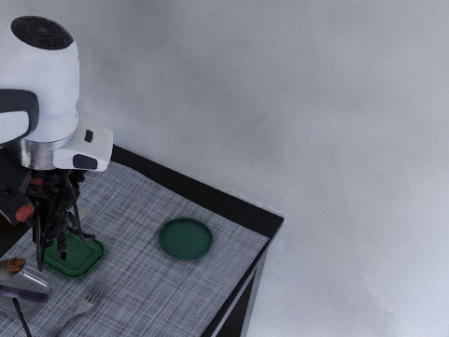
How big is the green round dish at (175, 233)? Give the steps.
True span ~ 8.8 cm
Opposite edges: (158, 238), (212, 238)
Apparent span = 212 - 158 = 54 px
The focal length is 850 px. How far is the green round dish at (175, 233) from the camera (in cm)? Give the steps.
Distance = focal length * true span / apparent span = 850 * 8.8 / 54 = 138.5 cm
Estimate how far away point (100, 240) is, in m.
1.35
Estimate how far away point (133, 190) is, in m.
1.42
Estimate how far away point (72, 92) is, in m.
0.99
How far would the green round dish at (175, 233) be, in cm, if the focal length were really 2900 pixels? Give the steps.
Distance = focal length * true span / apparent span = 2900 * 8.8 / 54 = 472.6 cm
